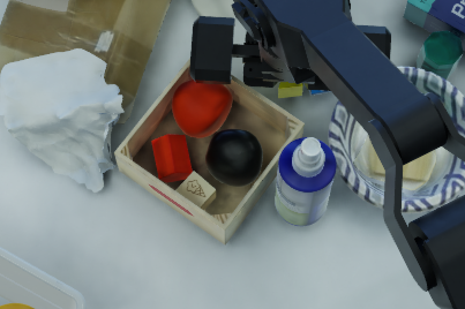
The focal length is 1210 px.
**the depth at the cardboard box at [125, 28]? In m, please. Reply in plain English.**
The cardboard box at [125, 28] sits 1.204 meters from the camera.

**Would a 0.07 meters slot accommodate the dark toy at [226, 150] widthwise? Yes or no?**
Yes

**What is the width of the white crumpled paper at [67, 106]? In m, please. Reply in plain English.**
The white crumpled paper at [67, 106] is approximately 0.122 meters in width.

